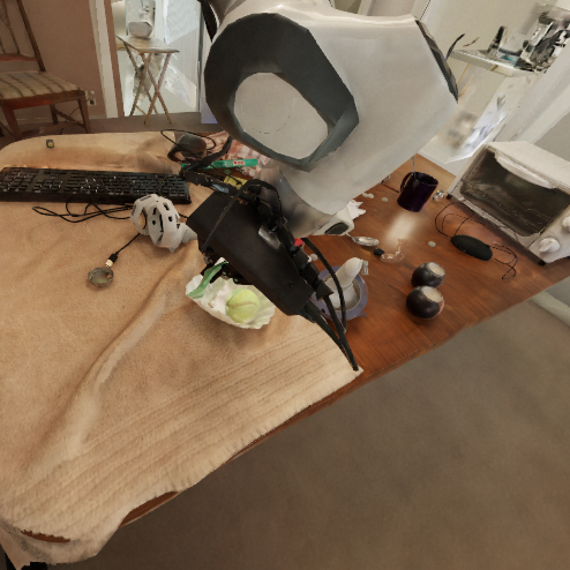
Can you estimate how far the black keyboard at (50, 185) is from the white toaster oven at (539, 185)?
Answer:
approximately 123.5 centimeters
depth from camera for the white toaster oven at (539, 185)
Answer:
approximately 88.0 centimeters
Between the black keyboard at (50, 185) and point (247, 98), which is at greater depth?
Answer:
the black keyboard at (50, 185)
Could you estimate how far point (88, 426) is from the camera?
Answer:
approximately 39.2 centimeters
